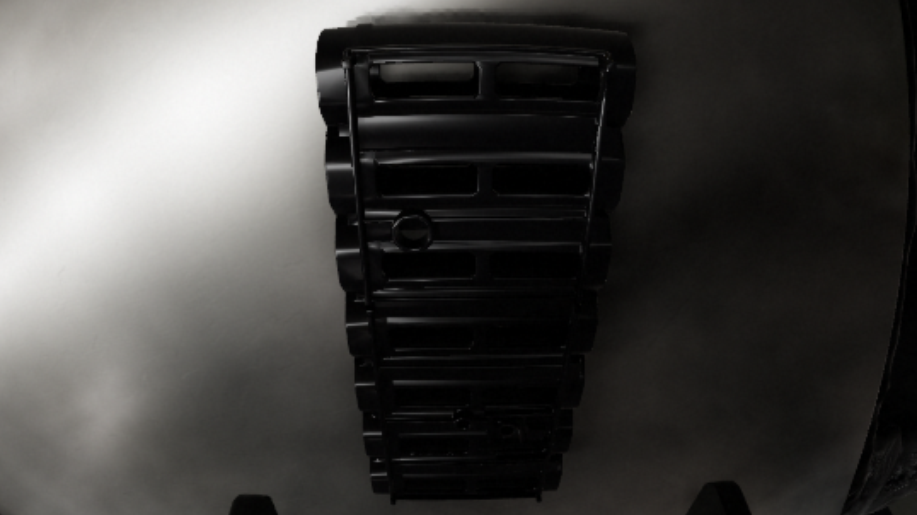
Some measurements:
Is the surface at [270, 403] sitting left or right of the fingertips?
left
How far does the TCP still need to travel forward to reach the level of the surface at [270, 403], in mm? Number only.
58
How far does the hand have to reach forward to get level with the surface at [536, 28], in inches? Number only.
1.7
